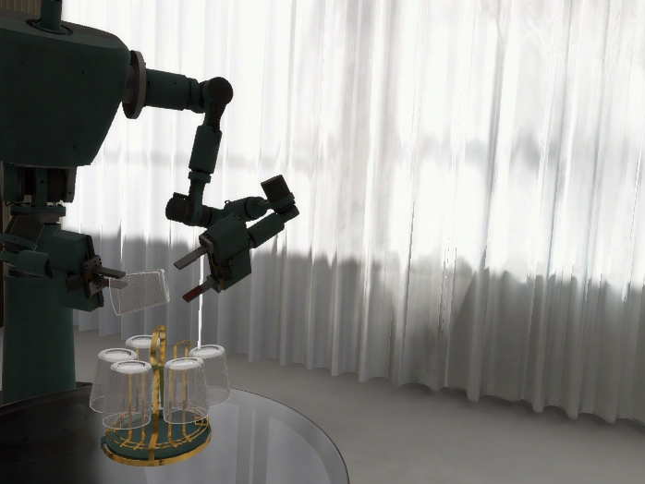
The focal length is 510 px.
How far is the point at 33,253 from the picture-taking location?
3.350 ft

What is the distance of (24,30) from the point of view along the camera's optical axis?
1.032 meters

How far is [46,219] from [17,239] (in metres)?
0.244

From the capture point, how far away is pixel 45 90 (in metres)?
1.092

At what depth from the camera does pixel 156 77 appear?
49.34 inches

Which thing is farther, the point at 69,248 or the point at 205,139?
the point at 205,139

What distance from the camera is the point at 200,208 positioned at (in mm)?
1283

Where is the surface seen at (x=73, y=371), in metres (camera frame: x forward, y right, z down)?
(1.355, -0.665, 0.345)

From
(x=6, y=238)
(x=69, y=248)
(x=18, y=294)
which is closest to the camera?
(x=69, y=248)

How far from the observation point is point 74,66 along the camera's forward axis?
1092 mm

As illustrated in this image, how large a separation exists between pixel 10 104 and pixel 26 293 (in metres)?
0.453

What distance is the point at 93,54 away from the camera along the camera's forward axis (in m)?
1.098

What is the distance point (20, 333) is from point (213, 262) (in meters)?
0.597

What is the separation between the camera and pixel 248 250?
3.481ft

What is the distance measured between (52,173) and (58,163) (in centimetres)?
7.4

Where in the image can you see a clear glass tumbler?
(130,288)

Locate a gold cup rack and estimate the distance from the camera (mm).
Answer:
[157, 372], 920 mm

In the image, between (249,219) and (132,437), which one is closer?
(132,437)

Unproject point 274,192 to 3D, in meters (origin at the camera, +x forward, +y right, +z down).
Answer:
(1.104, -0.106, -0.108)
